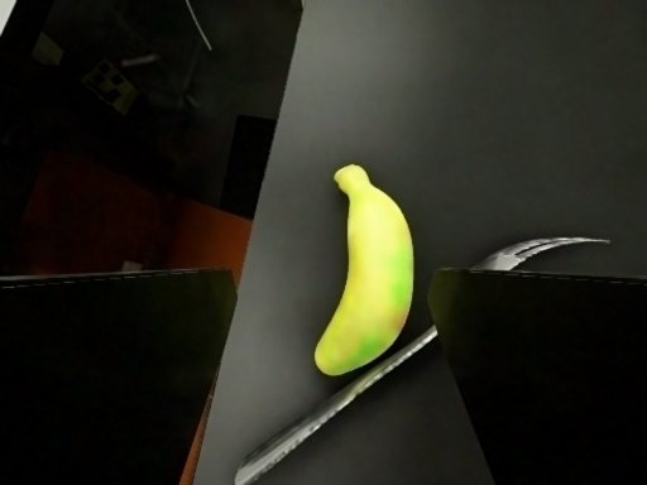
### Tell me how far into the scene the yellow banana toy seen at <379, 317> sits, measured from the camera. (Unit: centimeters)
13.2

### Based on this photo, what's the distance between the silver utensil seen at <308, 426> and the spot at pixel <111, 406> in centimeters?
10.9

### How far into the scene is the silver utensil seen at <308, 426>, counting from the camera in centimeters?
13.5

### So how far away from us is the spot at pixel <478, 44> in this picture in centimeters?
19.1

### How far away from the viewer does the spot at pixel <348, 70> sit in centimeters?
18.9

### So how far is the yellow banana toy seen at <379, 317> from the spot at pixel <402, 269> in centimeters?
2.1

